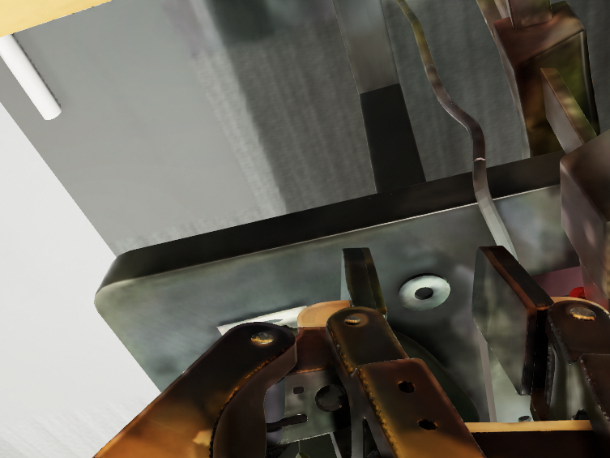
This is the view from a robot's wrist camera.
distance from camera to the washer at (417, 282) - 24.5 cm
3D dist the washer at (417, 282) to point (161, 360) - 11.7 cm
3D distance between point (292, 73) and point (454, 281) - 93.8 cm
